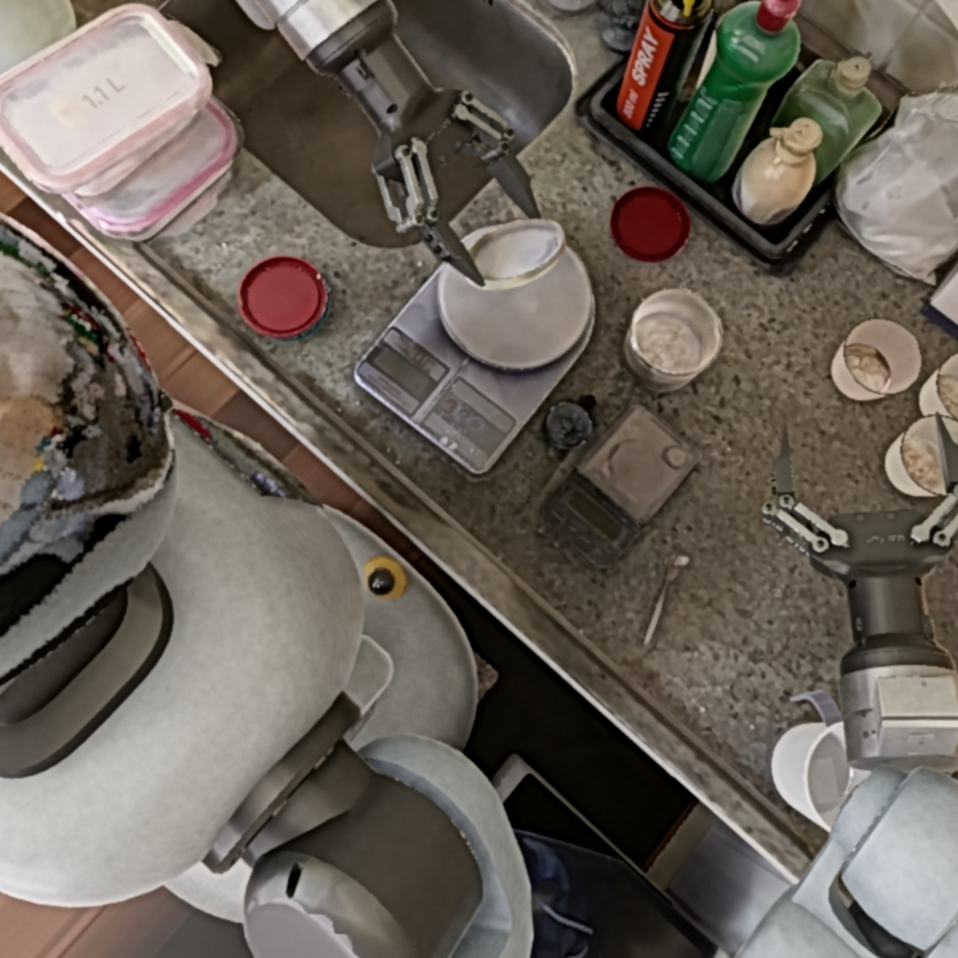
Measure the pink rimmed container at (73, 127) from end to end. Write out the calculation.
True size ≈ 18.8 cm
Endpoints: (15, 164), (182, 25)
Apparent size = √((182 - 15)² + (164 - 25)²) = 217 px
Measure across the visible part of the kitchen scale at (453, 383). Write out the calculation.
True size ≈ 15.7 cm
Endpoints: (425, 283), (554, 386)
Apparent size = √((554 - 425)² + (386 - 283)²) = 165 px
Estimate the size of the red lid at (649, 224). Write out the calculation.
True size ≈ 8.1 cm
Endpoints: (609, 224), (689, 224)
Apparent size = 689 - 609 = 80 px
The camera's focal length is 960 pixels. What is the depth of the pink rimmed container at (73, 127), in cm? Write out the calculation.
Depth = focal length · true size / apparent size = 960 · 18.8 / 217 = 83.2 cm
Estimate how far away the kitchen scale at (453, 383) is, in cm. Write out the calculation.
Depth = focal length · true size / apparent size = 960 · 15.7 / 165 = 91.3 cm
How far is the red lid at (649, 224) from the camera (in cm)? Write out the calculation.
Depth = focal length · true size / apparent size = 960 · 8.1 / 80 = 97.2 cm
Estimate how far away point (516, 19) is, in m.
1.07
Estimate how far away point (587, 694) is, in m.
0.84
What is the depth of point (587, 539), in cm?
86.2
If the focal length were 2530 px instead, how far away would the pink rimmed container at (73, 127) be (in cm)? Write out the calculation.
Depth = focal length · true size / apparent size = 2530 · 18.8 / 217 = 219.2 cm
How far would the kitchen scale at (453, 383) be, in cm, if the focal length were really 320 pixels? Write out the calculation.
Depth = focal length · true size / apparent size = 320 · 15.7 / 165 = 30.4 cm
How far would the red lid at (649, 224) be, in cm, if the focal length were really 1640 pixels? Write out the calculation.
Depth = focal length · true size / apparent size = 1640 · 8.1 / 80 = 166.1 cm
